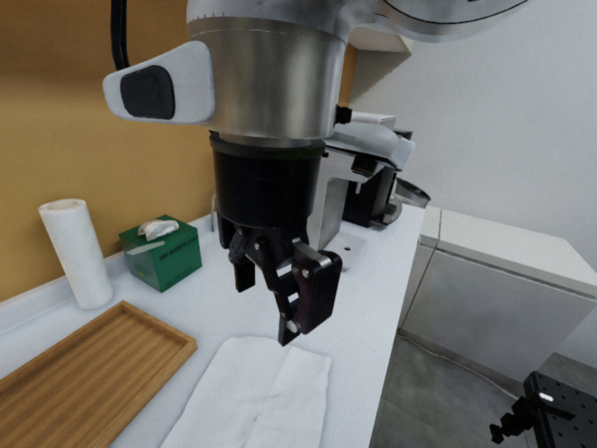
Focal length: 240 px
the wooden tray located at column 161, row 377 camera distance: 35.7 cm
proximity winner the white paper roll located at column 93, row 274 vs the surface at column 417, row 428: The white paper roll located at column 93, row 274
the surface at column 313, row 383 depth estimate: 38.1 cm
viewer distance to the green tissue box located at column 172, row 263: 53.3 cm
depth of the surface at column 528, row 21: 105.9 cm
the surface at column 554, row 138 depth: 115.1 cm
